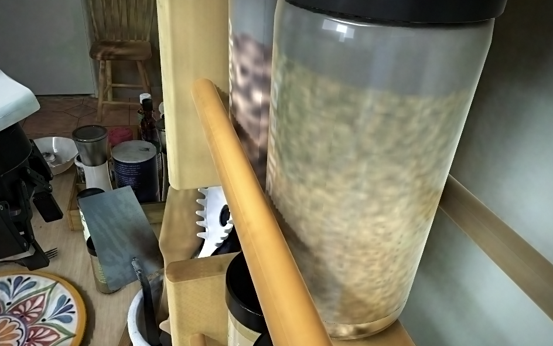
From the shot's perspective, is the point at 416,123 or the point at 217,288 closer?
the point at 416,123

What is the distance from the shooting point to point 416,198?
0.09m

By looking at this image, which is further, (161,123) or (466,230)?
(161,123)

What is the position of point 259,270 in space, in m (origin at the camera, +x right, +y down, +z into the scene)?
(-0.003, 0.020, 0.086)

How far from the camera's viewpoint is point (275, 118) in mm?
97

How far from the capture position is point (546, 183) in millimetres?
112

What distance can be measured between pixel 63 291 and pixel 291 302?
0.74 metres

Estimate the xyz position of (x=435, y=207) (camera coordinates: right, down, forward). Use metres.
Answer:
(0.039, 0.008, 0.103)

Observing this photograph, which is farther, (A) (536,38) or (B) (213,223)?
(B) (213,223)

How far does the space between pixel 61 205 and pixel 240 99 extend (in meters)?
0.90

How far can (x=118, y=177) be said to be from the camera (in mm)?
843

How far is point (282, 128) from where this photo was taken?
0.09 meters

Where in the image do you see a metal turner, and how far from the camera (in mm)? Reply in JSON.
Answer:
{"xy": [127, 227], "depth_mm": 525}

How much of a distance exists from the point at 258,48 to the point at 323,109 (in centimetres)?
5.5

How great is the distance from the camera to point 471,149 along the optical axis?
0.14 meters

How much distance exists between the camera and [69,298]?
694 millimetres

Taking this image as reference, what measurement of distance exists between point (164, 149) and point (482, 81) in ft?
2.58

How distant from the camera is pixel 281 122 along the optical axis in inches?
3.71
